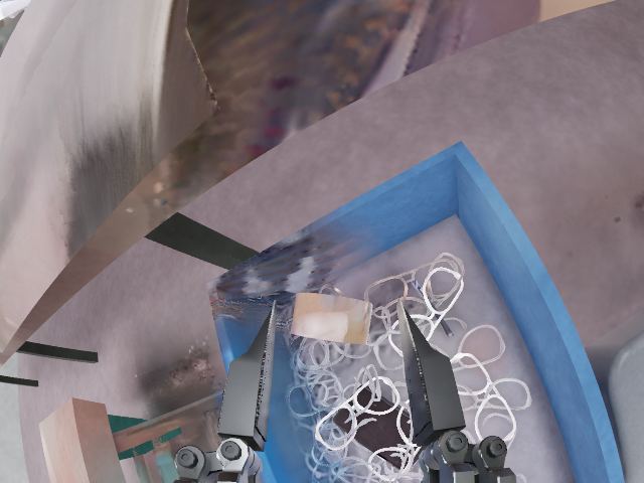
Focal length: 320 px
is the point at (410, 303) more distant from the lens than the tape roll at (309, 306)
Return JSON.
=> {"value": true}
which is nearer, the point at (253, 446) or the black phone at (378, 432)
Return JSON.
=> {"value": "point at (253, 446)"}
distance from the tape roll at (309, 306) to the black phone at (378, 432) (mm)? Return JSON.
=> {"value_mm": 204}
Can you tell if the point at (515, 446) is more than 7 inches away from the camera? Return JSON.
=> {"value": true}
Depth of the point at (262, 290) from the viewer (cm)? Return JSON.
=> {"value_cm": 52.0}
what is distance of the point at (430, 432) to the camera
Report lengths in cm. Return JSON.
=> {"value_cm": 8.1}
